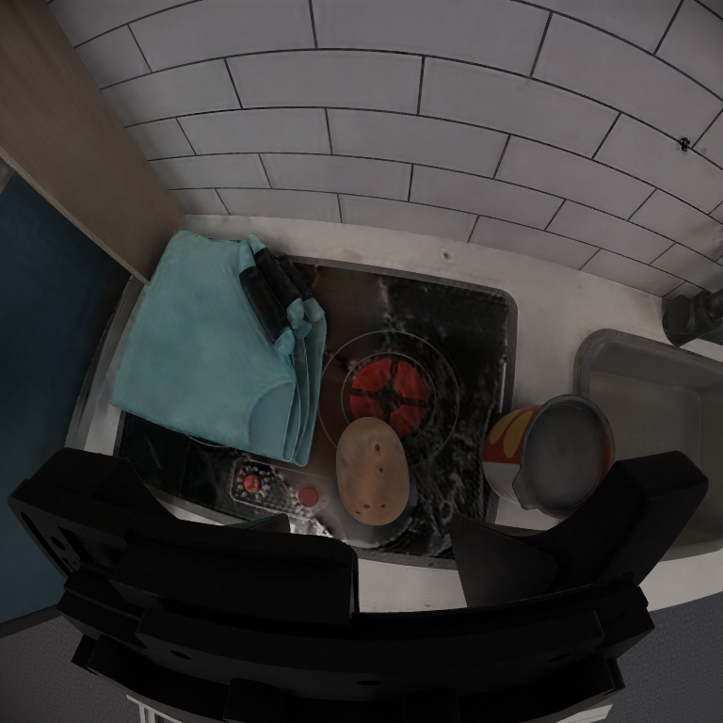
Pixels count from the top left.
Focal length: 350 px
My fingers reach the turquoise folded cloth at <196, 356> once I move 116 mm to the left, 42 mm up and 92 mm forward.
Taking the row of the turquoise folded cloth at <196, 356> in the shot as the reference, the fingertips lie below it.
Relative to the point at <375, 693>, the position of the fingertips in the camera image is higher.
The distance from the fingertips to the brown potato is 43 mm.
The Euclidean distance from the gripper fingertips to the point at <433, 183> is 197 mm.
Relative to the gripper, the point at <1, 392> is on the left.
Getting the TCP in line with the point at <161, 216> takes 171 mm to the left and 137 mm up.
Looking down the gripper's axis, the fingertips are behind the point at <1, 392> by 32 mm.
